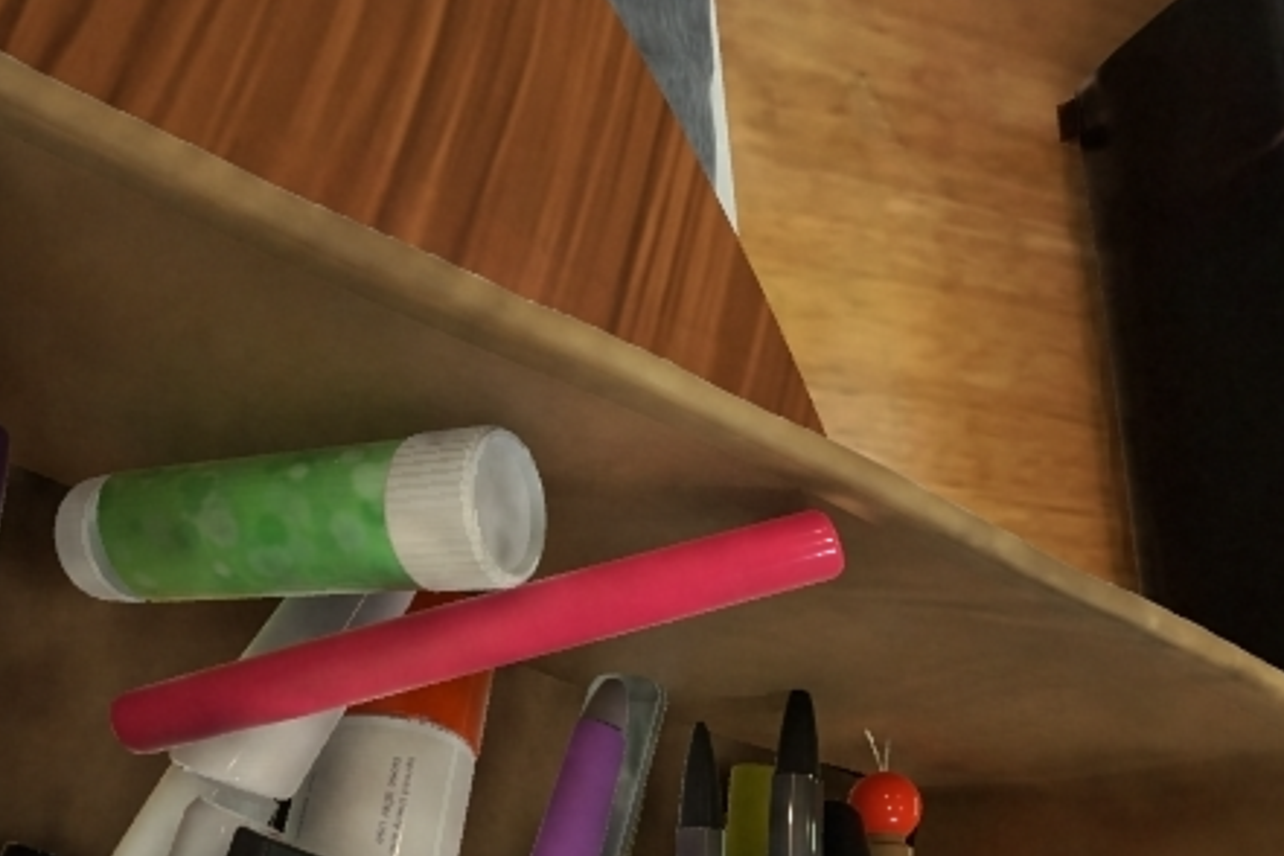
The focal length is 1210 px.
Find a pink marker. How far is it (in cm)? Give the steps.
Pixel: (510, 630)
Opposite edges: (113, 729), (838, 539)
Size in pixels = √((838 − 113)² + (729 − 539)²) = 749 px
Physical size ≈ 9.3 cm
Depth = focal length × physical size / size in pixels = 1210 × 9.3 / 749 = 15.0 cm
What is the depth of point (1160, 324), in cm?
158.6
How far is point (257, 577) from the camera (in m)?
0.156
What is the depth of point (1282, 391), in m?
1.410
